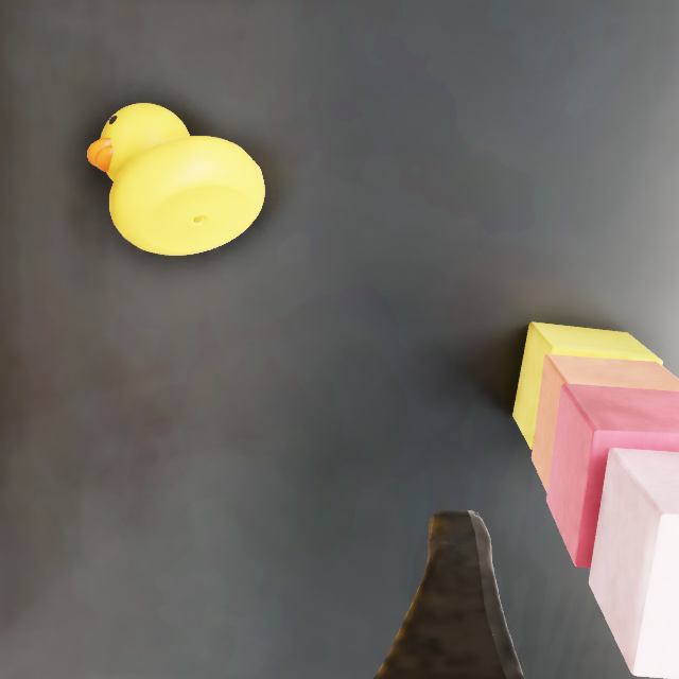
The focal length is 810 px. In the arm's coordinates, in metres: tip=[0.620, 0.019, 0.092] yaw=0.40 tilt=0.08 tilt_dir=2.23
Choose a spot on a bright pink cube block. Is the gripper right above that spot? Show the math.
Bright pink cube block: pixel (576, 512)
Spot straight below the gripper: (500, 311)
Error right in the image: about 0.004 m
Error up in the image: about -0.027 m
Image right, in the arm's axes = (cos(yaw), sin(yaw)) = (cos(0.40), sin(0.40)) = (0.921, 0.389)
Image up, in the arm's axes = (-sin(yaw), cos(yaw)) = (-0.389, 0.921)
Move = error right * image right + error up * image up = 0.004 * (0.921, 0.389) + (-0.027) * (-0.389, 0.921) = (0.014, -0.023) m
New position = tip + move = (0.620, 0.019) + (0.014, -0.023) = (0.634, -0.004) m
Distance to move = sqrt(0.014^2 + (-0.023)^2) = 0.027 m
Lined up (within 0.02 m)? 0.027 >= 0.02, so no
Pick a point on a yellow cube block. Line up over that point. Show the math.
Yellow cube block: pixel (540, 336)
Spot straight below the gripper: (500, 311)
Error right in the image: about 0.011 m
Error up in the image: about -0.003 m
Image right, in the arm's axes = (cos(yaw), sin(yaw)) = (cos(0.40), sin(0.40)) = (0.921, 0.389)
Image up, in the arm's axes = (-sin(yaw), cos(yaw)) = (-0.389, 0.921)
Move = error right * image right + error up * image up = 0.011 * (0.921, 0.389) + (-0.003) * (-0.389, 0.921) = (0.011, 0.002) m
New position = tip + move = (0.620, 0.019) + (0.011, 0.002) = (0.631, 0.021) m
Distance to move = sqrt(0.011^2 + 0.002^2) = 0.011 m
Already lined up (within 0.02 m)? 0.011 < 0.02, so yes
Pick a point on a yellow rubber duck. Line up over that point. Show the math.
Yellow rubber duck: pixel (222, 183)
Spot straight below the gripper: (500, 311)
Error right in the image: about -0.088 m
Error up in the image: about 0.046 m
Image right, in the arm's axes = (cos(yaw), sin(yaw)) = (cos(0.40), sin(0.40)) = (0.921, 0.389)
Image up, in the arm's axes = (-sin(yaw), cos(yaw)) = (-0.389, 0.921)
Move = error right * image right + error up * image up = -0.088 * (0.921, 0.389) + 0.046 * (-0.389, 0.921) = (-0.099, 0.008) m
New position = tip + move = (0.620, 0.019) + (-0.099, 0.008) = (0.521, 0.027) m
Distance to move = sqrt((-0.099)^2 + 0.008^2) = 0.099 m
Already lined up (within 0.02 m)? 0.099 >= 0.02, so no
